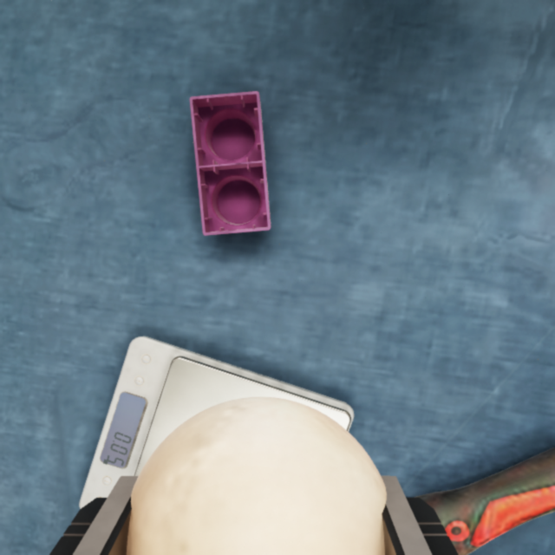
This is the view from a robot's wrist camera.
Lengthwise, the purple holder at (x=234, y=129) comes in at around 6.5 cm.
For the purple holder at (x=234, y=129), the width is 3.1 cm.
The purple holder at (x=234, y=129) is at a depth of 27.6 cm.
